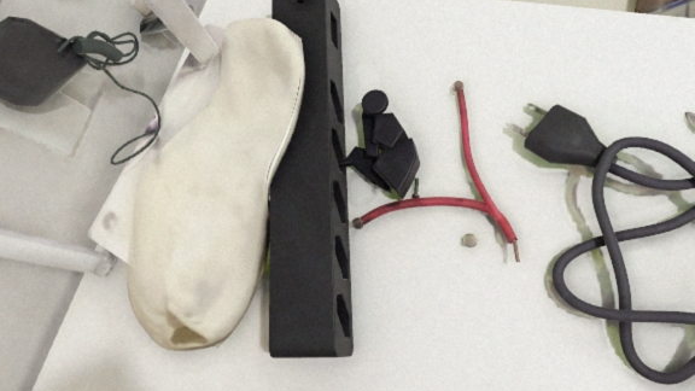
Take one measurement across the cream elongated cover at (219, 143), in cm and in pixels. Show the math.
True span: about 24.3 cm
Endpoints: (174, 350), (247, 19)
Apparent span = sqrt((247 - 174)^2 + (350 - 19)^2) = 339 px
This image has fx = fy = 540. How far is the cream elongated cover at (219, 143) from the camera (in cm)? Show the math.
Distance = focal length * true span / apparent span = 540 * 24.3 / 339 = 38.7 cm
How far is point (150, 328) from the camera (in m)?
0.393
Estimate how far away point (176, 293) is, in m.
0.371
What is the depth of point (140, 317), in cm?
39.7
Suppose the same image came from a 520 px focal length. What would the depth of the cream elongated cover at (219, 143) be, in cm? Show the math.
Distance = focal length * true span / apparent span = 520 * 24.3 / 339 = 37.3 cm
